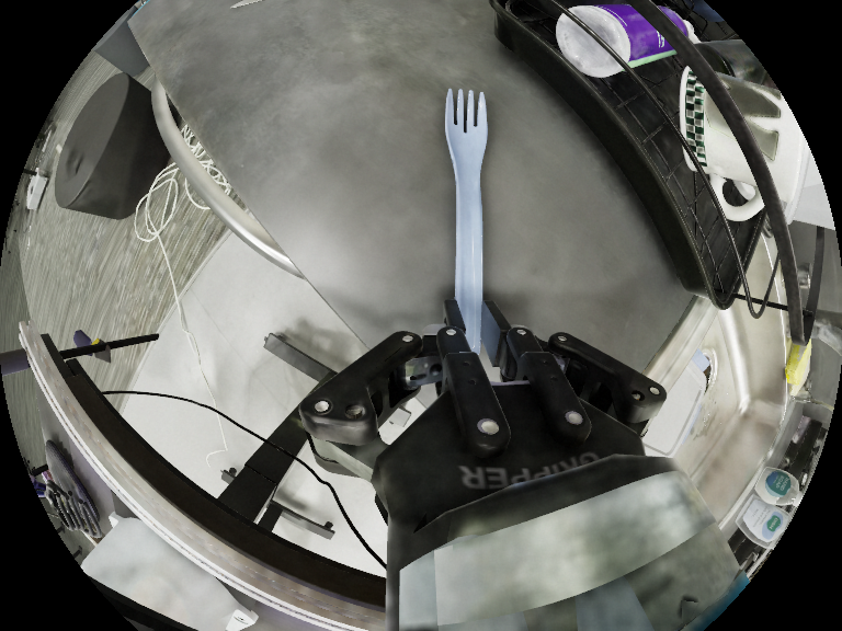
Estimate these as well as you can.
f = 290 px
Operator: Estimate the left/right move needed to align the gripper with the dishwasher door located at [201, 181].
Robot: left 25.9 cm
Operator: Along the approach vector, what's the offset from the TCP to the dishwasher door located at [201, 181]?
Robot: roughly 12.0 cm
